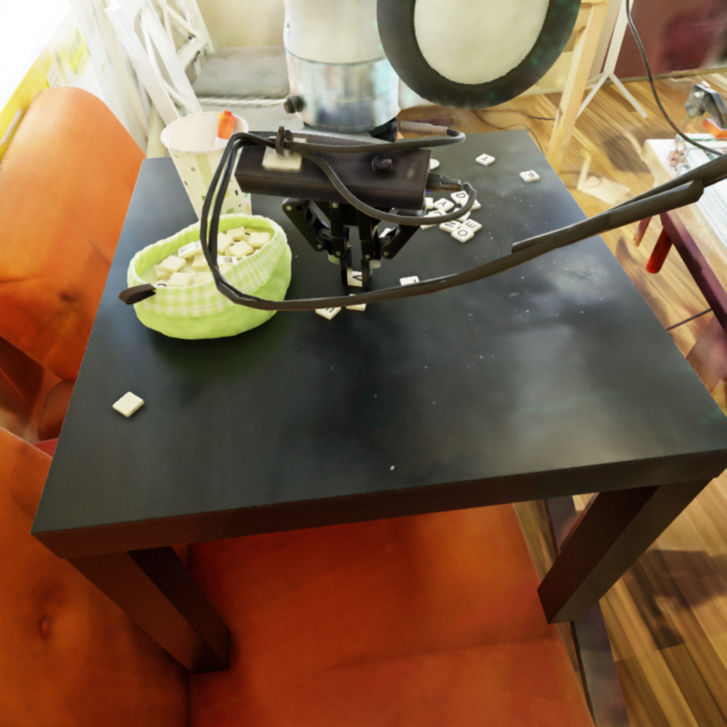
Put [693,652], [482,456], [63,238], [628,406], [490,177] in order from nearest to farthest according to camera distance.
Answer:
[482,456], [628,406], [490,177], [63,238], [693,652]

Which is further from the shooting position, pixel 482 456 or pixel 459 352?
pixel 459 352

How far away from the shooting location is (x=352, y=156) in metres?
0.37

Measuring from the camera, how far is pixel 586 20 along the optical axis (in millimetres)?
1765

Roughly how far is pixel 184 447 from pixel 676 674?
3.914 feet

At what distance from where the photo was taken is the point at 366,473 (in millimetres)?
414

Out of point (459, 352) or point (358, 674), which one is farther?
point (358, 674)

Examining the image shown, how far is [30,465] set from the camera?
0.60m

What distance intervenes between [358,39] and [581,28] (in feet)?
6.05

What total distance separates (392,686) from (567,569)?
0.911 ft

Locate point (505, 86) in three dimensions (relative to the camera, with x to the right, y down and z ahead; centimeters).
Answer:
(7.4, -14.4, 28.0)

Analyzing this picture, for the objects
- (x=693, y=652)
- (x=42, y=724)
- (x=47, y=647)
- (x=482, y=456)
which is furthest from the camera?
(x=693, y=652)

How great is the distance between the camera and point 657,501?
0.48 meters

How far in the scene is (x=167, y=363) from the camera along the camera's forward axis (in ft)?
1.62

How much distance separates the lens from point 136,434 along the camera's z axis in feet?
1.45

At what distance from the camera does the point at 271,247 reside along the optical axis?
20.25 inches

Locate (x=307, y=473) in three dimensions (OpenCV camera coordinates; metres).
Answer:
(-0.043, 0.085, 0.415)

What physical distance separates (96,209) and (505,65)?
79.9 cm

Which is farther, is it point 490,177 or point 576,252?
point 490,177

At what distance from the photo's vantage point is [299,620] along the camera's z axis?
2.515 ft

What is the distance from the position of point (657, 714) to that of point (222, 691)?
0.89 m

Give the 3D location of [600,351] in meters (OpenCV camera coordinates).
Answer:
(0.218, -0.011, 0.492)

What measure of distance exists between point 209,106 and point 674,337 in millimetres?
1789
